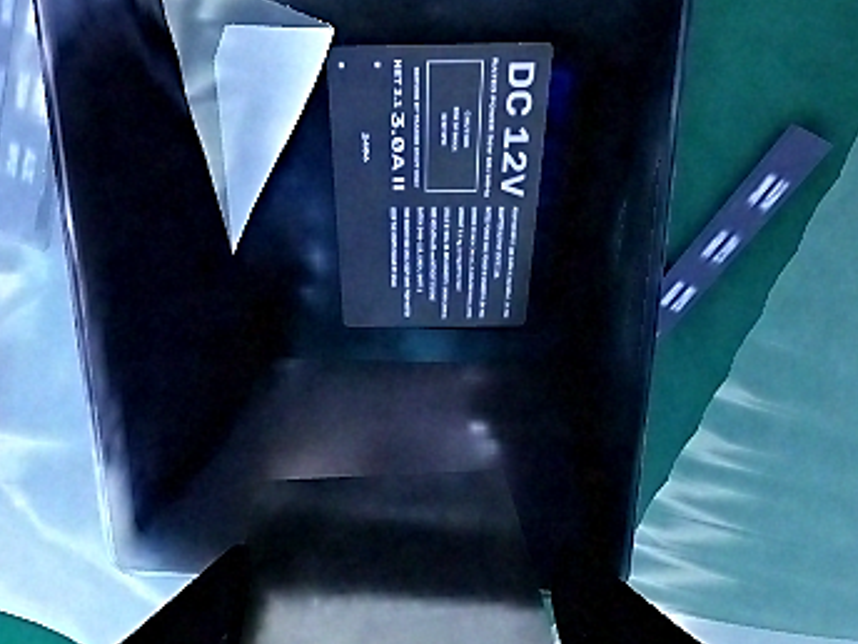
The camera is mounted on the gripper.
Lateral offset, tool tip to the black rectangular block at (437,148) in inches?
right by 0.3 in

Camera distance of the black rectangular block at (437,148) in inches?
about 4.9 in

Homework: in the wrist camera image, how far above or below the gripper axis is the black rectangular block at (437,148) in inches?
up by 3.1 in

